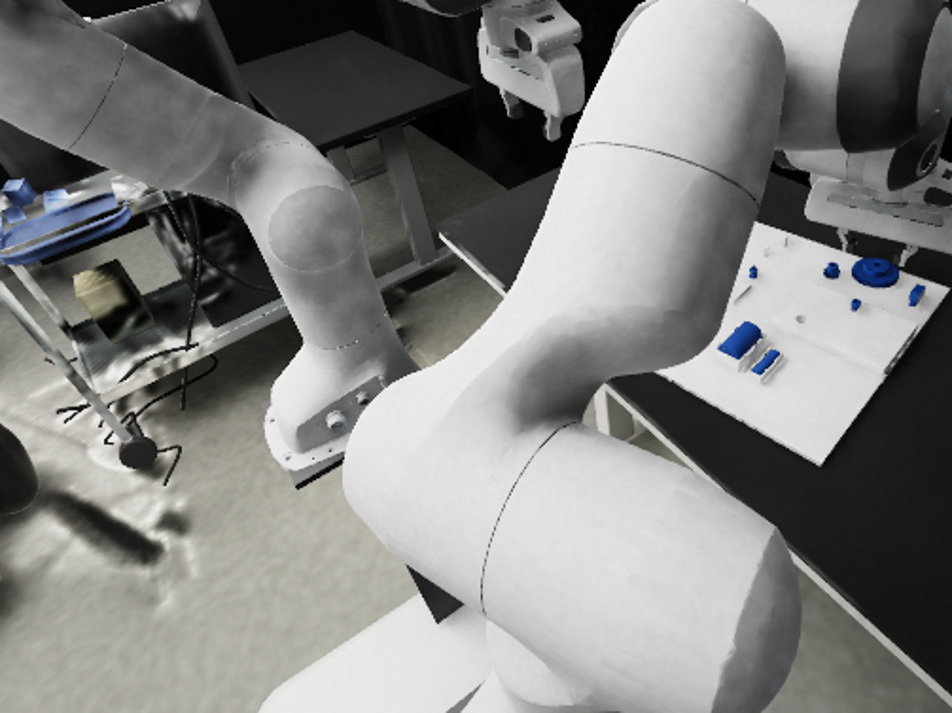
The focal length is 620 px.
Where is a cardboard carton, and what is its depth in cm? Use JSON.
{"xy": [125, 286], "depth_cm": 189.3}
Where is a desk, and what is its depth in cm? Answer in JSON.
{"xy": [379, 101], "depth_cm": 219.1}
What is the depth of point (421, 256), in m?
2.481
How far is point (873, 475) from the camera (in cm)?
68.4
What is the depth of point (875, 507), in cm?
65.6
